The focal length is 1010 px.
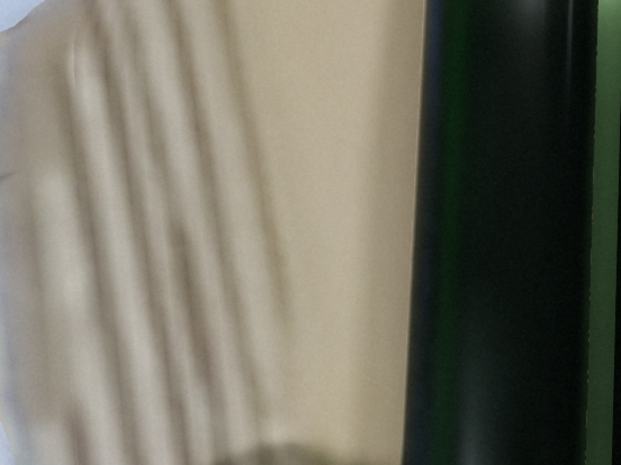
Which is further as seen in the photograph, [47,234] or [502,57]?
[47,234]

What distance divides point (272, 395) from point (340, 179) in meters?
0.03

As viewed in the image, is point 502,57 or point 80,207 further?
point 80,207

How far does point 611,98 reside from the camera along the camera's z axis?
0.10 m

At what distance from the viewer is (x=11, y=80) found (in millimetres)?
121

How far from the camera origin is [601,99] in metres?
0.10

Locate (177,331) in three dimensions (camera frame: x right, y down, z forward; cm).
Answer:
(-1.6, 1.2, 12.1)

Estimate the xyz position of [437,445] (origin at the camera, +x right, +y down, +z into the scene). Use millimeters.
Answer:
(11, 19, 91)

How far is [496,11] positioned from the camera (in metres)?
0.10

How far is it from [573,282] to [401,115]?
0.147 feet

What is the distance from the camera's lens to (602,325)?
93 millimetres

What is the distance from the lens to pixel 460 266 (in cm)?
9.2

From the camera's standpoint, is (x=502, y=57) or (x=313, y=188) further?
(x=313, y=188)

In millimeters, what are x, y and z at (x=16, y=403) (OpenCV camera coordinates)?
(-33, 19, 115)

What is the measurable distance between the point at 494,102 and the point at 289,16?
0.05m

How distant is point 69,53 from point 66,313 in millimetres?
31

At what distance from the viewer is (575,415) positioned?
0.09m

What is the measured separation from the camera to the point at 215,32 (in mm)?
134

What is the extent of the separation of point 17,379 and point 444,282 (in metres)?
0.05

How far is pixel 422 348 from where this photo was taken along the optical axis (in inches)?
3.68
